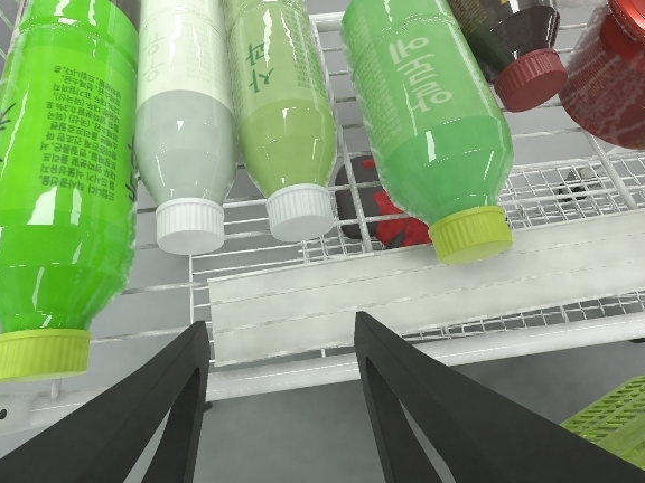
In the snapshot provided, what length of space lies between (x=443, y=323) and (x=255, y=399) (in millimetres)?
410

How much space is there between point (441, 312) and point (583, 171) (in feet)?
2.02

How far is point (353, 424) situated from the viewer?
1.620 feet

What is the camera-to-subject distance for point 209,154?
14.9 centimetres

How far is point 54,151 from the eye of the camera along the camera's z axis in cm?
12.2

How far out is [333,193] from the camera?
0.51m

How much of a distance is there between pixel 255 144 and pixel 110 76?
0.08 m

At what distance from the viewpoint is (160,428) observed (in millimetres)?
457

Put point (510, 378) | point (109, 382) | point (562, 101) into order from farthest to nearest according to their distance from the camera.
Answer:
point (510, 378), point (109, 382), point (562, 101)

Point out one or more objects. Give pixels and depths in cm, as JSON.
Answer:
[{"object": "pale green bottle", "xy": [264, 101], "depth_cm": 15.6}, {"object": "light green bottle", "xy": [438, 154], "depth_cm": 14.9}, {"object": "white bottle", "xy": [174, 66], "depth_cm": 15.6}]

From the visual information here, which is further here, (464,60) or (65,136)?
(464,60)

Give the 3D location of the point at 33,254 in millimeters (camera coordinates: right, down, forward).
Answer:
(-104, 5, 107)

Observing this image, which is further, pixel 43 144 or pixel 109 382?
pixel 109 382

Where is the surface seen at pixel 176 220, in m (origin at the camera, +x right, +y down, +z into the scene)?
(-0.064, -0.009, 0.137)

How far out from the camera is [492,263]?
0.19m

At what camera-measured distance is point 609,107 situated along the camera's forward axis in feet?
0.70

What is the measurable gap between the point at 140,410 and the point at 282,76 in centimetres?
15.2

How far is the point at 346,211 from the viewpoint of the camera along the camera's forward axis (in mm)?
458
